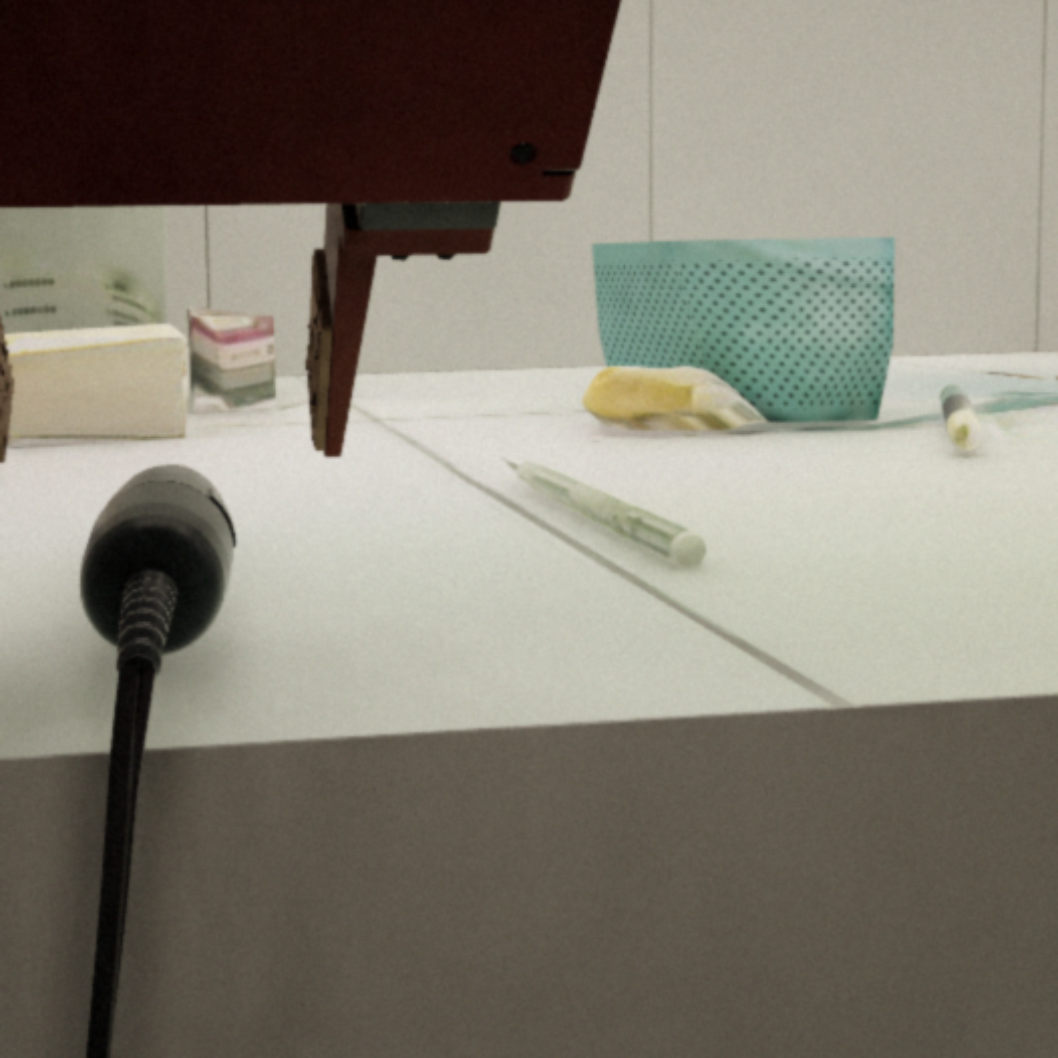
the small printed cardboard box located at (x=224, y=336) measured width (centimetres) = 4.3
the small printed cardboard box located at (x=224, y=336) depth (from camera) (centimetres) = 65.3
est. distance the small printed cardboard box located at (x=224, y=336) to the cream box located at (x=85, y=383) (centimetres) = 11.1
